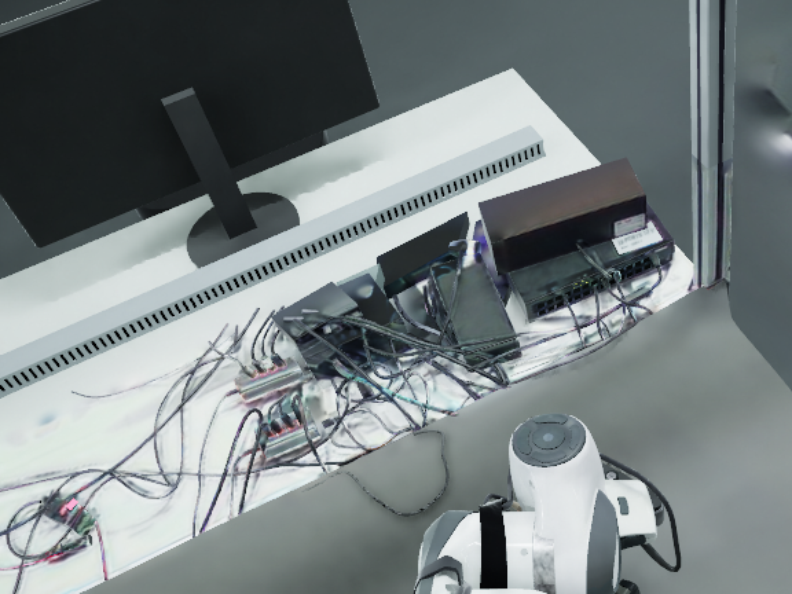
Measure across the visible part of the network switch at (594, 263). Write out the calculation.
Real size ≈ 26.3 cm
Opposite edges: (518, 302), (666, 228)
Size in the image = √((666 − 518)² + (302 − 228)²) = 165 px
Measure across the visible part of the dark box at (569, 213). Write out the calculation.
Real size ≈ 25.1 cm
Opposite edges: (486, 239), (644, 191)
Size in the image = √((644 − 486)² + (239 − 191)²) = 165 px
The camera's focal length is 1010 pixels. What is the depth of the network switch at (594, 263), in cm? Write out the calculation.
Distance = focal length × real size / size in the image = 1010 × 26.3 / 165 = 161.0 cm
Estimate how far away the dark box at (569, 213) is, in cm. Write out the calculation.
Distance = focal length × real size / size in the image = 1010 × 25.1 / 165 = 153.6 cm
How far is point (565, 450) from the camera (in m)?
0.91
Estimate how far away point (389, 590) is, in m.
1.27
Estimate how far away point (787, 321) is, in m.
2.42
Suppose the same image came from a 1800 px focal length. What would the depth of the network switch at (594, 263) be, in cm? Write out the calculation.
Distance = focal length × real size / size in the image = 1800 × 26.3 / 165 = 286.9 cm
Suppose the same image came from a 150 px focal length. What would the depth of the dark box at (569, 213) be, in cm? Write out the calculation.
Distance = focal length × real size / size in the image = 150 × 25.1 / 165 = 22.8 cm
